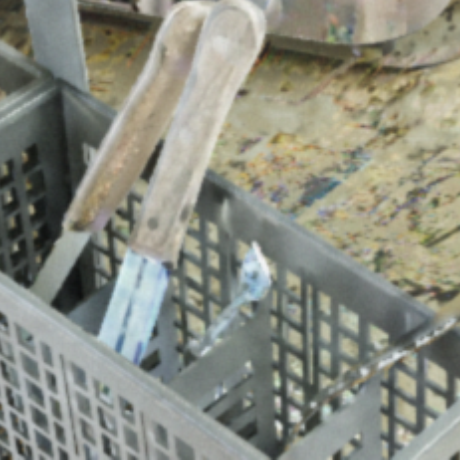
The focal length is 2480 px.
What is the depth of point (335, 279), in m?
0.913
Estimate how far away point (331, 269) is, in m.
0.912
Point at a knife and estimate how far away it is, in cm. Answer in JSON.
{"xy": [126, 335], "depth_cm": 96.4}
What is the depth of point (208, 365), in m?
0.943
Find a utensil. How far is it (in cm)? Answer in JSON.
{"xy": [435, 321], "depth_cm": 86.7}
